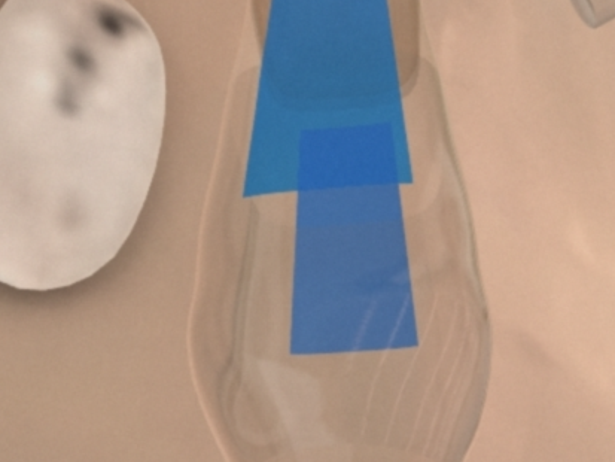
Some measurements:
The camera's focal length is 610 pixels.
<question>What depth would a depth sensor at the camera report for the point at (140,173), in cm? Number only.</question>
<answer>20.8</answer>
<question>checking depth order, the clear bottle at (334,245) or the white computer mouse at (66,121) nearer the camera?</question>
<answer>clear bottle</answer>
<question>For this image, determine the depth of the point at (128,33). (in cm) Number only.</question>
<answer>22.2</answer>
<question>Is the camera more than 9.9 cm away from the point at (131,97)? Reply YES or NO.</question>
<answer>YES</answer>
